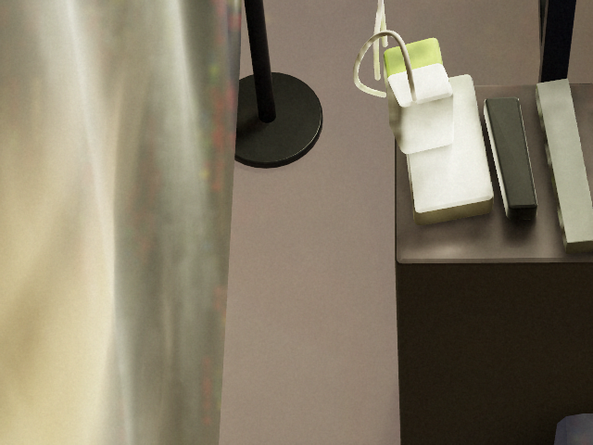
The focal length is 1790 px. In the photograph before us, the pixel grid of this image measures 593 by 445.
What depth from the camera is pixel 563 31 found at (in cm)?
190.7

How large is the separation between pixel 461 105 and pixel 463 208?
4.02 inches

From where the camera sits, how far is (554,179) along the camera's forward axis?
5.071 feet

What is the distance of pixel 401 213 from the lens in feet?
5.12

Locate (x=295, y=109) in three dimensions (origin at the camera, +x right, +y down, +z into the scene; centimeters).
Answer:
(-0.2, -14.2, 226.3)

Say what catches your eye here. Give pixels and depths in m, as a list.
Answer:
- grey-green bar (577,192): 1.537 m

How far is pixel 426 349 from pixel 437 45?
0.969ft

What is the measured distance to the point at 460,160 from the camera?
1.55 m

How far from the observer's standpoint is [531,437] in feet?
6.09

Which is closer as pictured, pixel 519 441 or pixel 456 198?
pixel 456 198

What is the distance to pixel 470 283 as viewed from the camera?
1563mm

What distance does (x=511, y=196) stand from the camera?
5.041 ft

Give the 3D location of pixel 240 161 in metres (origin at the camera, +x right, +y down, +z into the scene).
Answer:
(-0.070, -0.076, 2.239)

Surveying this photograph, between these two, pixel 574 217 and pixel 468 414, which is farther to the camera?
pixel 468 414

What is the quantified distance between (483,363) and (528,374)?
0.164 ft

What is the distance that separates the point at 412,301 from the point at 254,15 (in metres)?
0.61

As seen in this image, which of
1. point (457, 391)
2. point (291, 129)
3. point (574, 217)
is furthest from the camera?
point (291, 129)

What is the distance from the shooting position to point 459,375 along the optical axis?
172.8 centimetres
